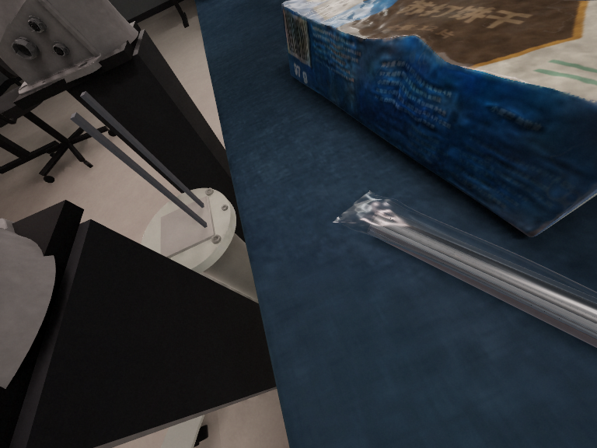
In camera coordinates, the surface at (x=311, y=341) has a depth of 8.9 cm.
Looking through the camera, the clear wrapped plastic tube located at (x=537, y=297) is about 7.0 cm away.
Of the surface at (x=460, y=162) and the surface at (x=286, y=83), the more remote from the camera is the surface at (x=286, y=83).
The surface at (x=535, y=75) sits 6.5 cm from the camera.
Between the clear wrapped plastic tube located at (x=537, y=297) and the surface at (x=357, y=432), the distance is 7.2 cm.
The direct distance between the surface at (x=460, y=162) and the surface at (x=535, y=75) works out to 3.4 cm.
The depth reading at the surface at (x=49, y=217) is 16.2 cm.
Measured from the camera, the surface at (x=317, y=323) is 9.2 cm away.
